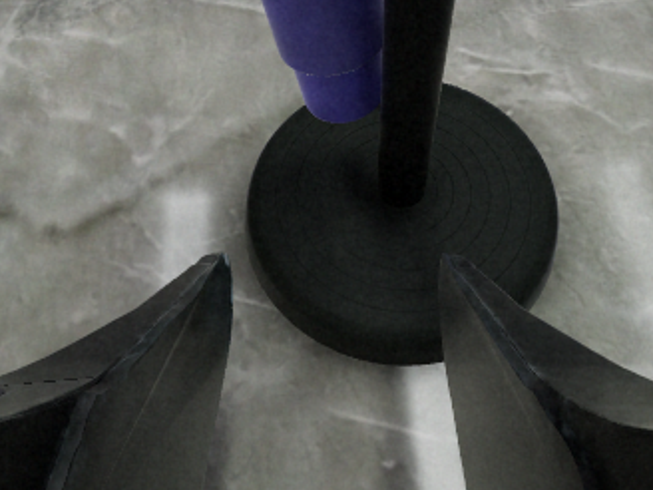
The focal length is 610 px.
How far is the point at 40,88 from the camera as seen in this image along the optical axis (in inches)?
10.26

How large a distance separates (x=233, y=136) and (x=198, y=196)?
0.03m

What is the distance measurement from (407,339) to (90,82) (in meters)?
0.17

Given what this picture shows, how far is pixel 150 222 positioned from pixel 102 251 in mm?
20

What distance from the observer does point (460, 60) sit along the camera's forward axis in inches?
10.25

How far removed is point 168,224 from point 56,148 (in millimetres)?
60

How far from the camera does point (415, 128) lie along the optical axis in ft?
0.56

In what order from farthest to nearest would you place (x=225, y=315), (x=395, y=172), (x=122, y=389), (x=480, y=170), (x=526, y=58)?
(x=526, y=58)
(x=480, y=170)
(x=395, y=172)
(x=225, y=315)
(x=122, y=389)

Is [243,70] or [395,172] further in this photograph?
[243,70]

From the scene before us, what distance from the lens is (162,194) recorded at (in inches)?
9.30

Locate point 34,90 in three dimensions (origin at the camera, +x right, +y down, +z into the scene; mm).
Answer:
(-123, -65, 260)

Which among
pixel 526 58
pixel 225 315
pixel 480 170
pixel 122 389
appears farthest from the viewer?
pixel 526 58

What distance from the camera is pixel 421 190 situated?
0.663 feet

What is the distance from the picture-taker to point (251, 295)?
217mm

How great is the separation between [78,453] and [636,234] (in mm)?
209

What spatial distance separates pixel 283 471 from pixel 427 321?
0.06 metres

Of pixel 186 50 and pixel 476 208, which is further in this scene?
pixel 186 50

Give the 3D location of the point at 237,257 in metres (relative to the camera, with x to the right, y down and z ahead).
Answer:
(-0.032, 0.005, 0.223)

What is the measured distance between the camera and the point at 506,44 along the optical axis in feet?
0.86

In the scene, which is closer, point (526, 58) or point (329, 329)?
point (329, 329)

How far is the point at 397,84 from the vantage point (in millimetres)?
156

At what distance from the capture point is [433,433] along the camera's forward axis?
0.639ft

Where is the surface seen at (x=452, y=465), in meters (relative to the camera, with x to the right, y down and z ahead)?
(0.039, 0.068, 0.190)
